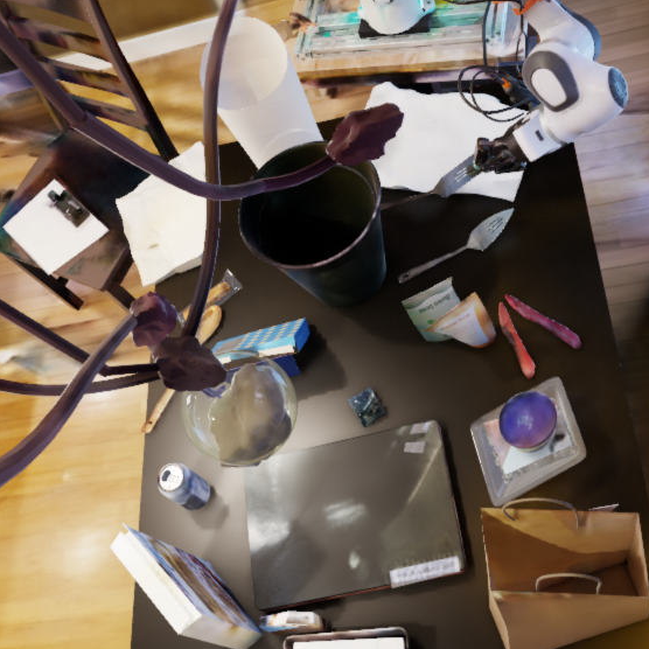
From the viewpoint of this photo, the printed food box located at column 186, row 584 is 144 centimeters away.
The image puts the brown paper bag located at column 556, row 560 at a depth of 144 centimeters.
Along the camera's viewing axis, the point at column 305, row 246 is 189 centimeters out.
In camera coordinates, the metal utensil located at column 447, row 183 has a depth of 183 centimeters.
The distance separating the brown paper bag located at column 556, row 560 and the printed food box located at column 186, row 584 is roughly 59 centimeters.
In the comparison between the laptop located at column 297, row 548 and the brown snack packet located at column 228, row 284, the closer to the camera is the laptop.
The Euclidean distance from the laptop located at column 297, row 548 to the point at column 424, row 60 measures 116 centimeters.
